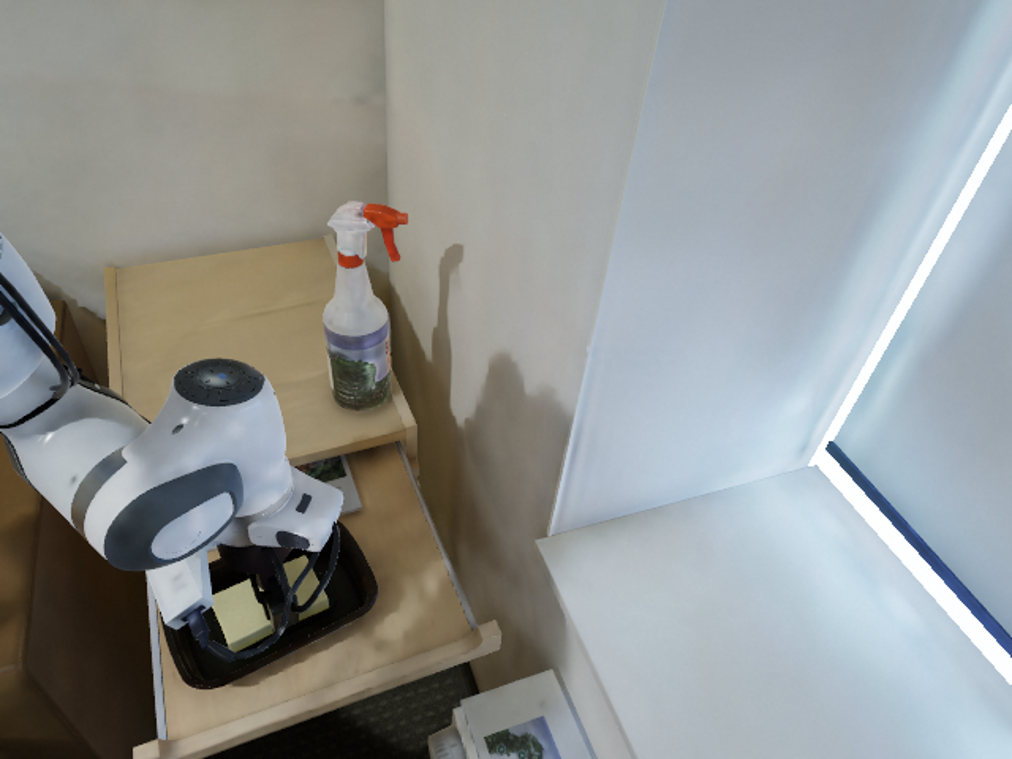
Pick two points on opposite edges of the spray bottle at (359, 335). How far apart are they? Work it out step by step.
Physical span: about 8.5 cm
Opposite edges: (324, 337), (388, 334)
Apparent span = sqrt((388 - 324)^2 + (337 - 334)^2) = 64 px
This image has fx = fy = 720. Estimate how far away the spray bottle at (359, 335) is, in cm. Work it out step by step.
Distance from the camera = focal length * physical span / apparent span = 720 * 8.5 / 64 = 95.6 cm
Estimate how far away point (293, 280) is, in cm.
125.3
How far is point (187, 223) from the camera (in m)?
1.258
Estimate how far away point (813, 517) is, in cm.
90.8
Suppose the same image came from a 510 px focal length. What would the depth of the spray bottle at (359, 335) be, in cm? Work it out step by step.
Distance from the camera = focal length * physical span / apparent span = 510 * 8.5 / 64 = 67.7 cm
